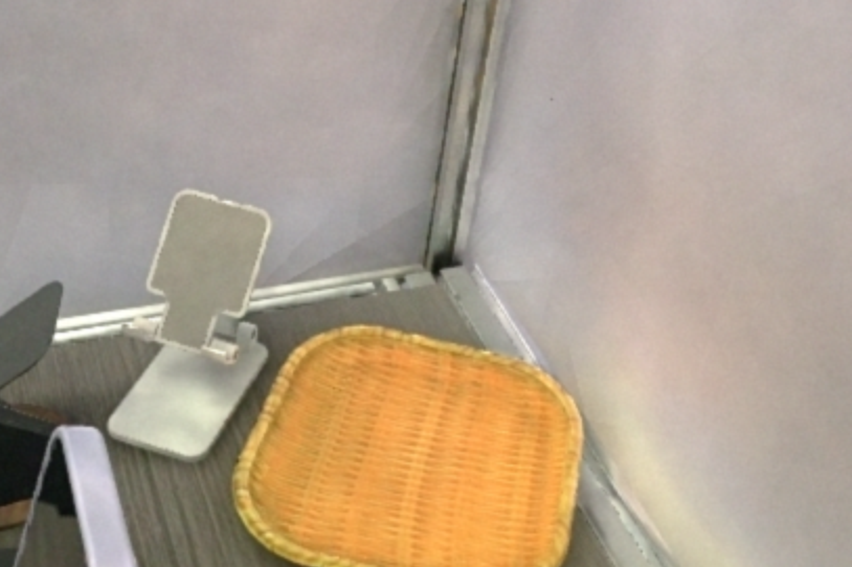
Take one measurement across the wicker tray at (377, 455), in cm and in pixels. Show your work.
Physical size ≈ 20.1 cm
Edges: (253, 423), (575, 503)
Size in pixels = √((575 - 253)² + (503 - 423)²) = 332 px
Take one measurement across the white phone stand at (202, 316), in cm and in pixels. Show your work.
Physical size ≈ 16.0 cm
Edges: (157, 451), (240, 203)
Size in pixels = √((240 - 157)² + (451 - 203)²) = 262 px
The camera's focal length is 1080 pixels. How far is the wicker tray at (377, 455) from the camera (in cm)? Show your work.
Depth = focal length · physical size / size in pixels = 1080 · 20.1 / 332 = 65.4 cm
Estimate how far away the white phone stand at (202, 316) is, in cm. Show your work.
Depth = focal length · physical size / size in pixels = 1080 · 16.0 / 262 = 66.0 cm
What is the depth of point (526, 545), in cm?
64.6
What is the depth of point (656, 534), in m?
0.68
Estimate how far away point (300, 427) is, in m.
0.69
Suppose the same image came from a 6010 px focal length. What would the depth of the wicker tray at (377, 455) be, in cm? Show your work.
Depth = focal length · physical size / size in pixels = 6010 · 20.1 / 332 = 363.9 cm
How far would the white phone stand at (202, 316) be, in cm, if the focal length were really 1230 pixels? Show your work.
Depth = focal length · physical size / size in pixels = 1230 · 16.0 / 262 = 75.1 cm
